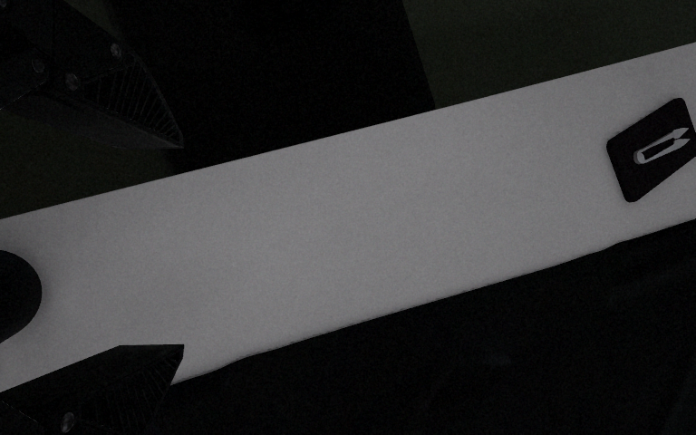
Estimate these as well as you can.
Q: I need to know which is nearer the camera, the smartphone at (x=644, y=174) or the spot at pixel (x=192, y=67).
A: The smartphone at (x=644, y=174).
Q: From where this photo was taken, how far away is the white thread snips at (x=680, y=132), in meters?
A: 0.563 meters.
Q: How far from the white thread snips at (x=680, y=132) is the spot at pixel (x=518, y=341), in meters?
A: 0.350 meters.
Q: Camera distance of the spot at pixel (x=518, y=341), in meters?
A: 0.446 meters.
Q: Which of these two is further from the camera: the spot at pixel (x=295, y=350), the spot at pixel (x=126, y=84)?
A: The spot at pixel (x=295, y=350).
